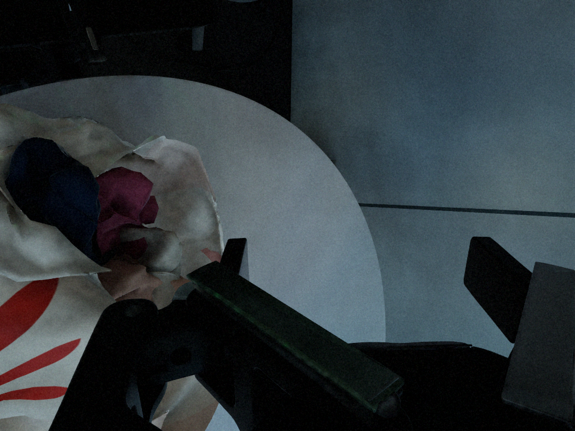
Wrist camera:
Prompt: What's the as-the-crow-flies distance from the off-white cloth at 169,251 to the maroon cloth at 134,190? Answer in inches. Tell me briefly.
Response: Roughly 2.8 inches in a straight line.

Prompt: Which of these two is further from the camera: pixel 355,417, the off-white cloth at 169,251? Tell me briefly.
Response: Probably the off-white cloth at 169,251.

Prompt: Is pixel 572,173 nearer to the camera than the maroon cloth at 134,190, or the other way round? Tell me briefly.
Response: The maroon cloth at 134,190 is the nearer one.

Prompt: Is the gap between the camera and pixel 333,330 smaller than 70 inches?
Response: Yes.

